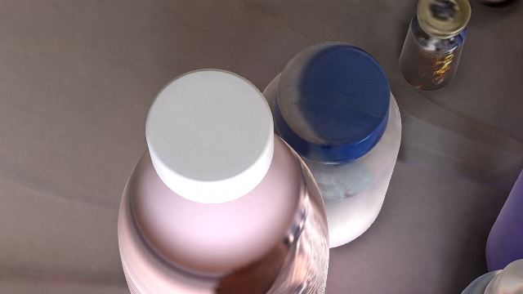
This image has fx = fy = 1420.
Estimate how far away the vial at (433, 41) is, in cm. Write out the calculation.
True size ~ 2.3 cm
Edge pixels: (407, 34), (461, 49)
Size in pixels = sqrt((461 - 407)**2 + (49 - 34)**2) = 56 px
Depth = focal length * true size / size in pixels = 1420 * 2.3 / 56 = 58.3 cm
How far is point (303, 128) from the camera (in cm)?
49.3
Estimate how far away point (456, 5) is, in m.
0.557
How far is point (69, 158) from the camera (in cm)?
58.4
